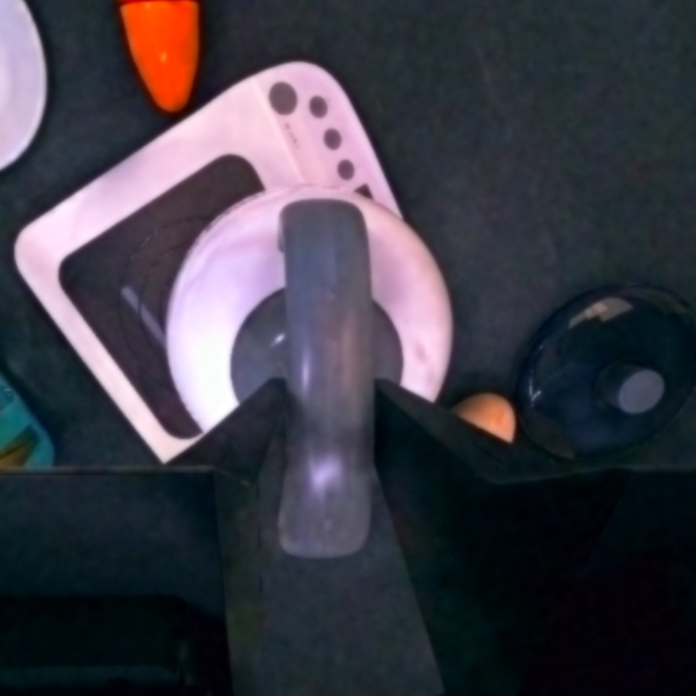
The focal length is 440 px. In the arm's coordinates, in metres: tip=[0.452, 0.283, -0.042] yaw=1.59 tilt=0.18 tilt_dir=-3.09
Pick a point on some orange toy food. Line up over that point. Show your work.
Orange toy food: at (159, 43)
Going straight down, the gripper lands at: (317, 383)
Offset right in the image ≈ -0.064 m
Offset up in the image ≈ 0.118 m
Image right, in the arm's axes = (cos(yaw), sin(yaw)) = (cos(1.59), sin(1.59)) = (-0.019, 1.000)
Image up, in the arm's axes = (-sin(yaw), cos(yaw)) = (-1.000, -0.019)
Move = offset right · image right + offset up · image up = -0.064 · (-0.019, 1.000) + 0.118 · (-1.000, -0.019) = (-0.117, -0.066) m
New position = tip + move = (0.452, 0.283) + (-0.117, -0.066) = (0.335, 0.217) m
Distance to move = √((-0.117)² + (-0.066)²) = 0.134 m
Lined up before moving (within 0.02 m)? 0.134 ≥ 0.02, so no
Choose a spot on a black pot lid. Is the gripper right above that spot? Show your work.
Black pot lid: at (618, 403)
Going straight down, the gripper lands at: (317, 383)
Offset right in the image ≈ 0.185 m
Offset up in the image ≈ -0.046 m
Image right, in the arm's axes = (cos(yaw), sin(yaw)) = (cos(1.59), sin(1.59)) = (-0.019, 1.000)
Image up, in the arm's axes = (-sin(yaw), cos(yaw)) = (-1.000, -0.019)
Move = offset right · image right + offset up · image up = 0.185 · (-0.019, 1.000) + (-0.046) · (-1.000, -0.019) = (0.042, 0.186) m
New position = tip + move = (0.452, 0.283) + (0.042, 0.186) = (0.494, 0.469) m
Distance to move = √(0.042² + 0.186²) = 0.191 m
Lined up (within 0.02 m)? 0.191 ≥ 0.02, so no
